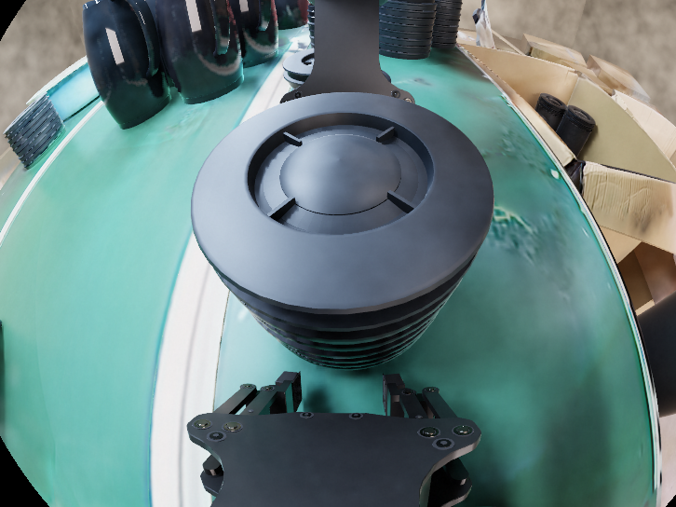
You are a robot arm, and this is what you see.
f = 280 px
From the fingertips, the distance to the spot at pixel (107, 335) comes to 19.1cm.
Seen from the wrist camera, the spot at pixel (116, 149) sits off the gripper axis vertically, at 23.2cm up.
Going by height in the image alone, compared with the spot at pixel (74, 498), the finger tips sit higher.
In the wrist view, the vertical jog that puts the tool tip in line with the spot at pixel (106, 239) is 8.5cm up.
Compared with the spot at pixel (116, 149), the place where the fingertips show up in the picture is lower.
